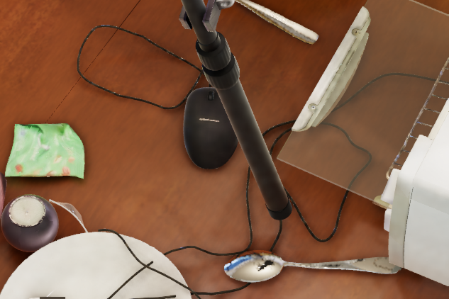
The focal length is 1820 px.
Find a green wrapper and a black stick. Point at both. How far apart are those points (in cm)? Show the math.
Green wrapper: at (53, 157), depth ≈ 213.1 cm
Black stick: at (222, 68), depth ≈ 175.8 cm
Gap across the image ≈ 21.3 cm
Depth gap = 213.1 − 175.8 = 37.3 cm
Straight-line distance = √(gap across the image² + depth gap²) = √(21.3² + 37.3²) = 43.0 cm
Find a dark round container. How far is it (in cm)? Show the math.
Location: (35, 219)
Edge pixels: (4, 236), (53, 208)
Span in pixels = √((53 − 4)² + (236 − 208)²) = 56 px
Physical span ≈ 6.4 cm
Depth = focal length × physical span / span in pixels = 1820 × 6.4 / 56 = 208.0 cm
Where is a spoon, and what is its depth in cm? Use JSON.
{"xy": [256, 262], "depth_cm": 203.3}
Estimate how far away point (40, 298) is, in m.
2.022
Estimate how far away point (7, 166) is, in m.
2.130
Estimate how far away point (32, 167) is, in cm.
212.4
